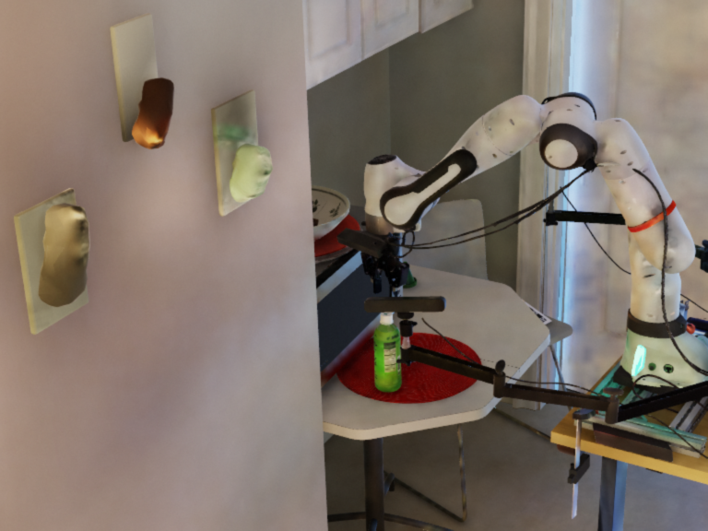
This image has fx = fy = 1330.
If I'm looking through this camera, how far away is the dark brown block at [663, 450]? [m]
Answer:
roughly 2.84 m
If I'm looking through this camera, how far away is pixel [350, 422]? [m]
Answer:
roughly 3.19 m
If I'm looking through this camera, how far away is pixel [46, 76]? [m]
Answer:
roughly 2.14 m
If I'm looking through this camera, how far away is pixel [111, 137]? [m]
Answer:
roughly 2.31 m
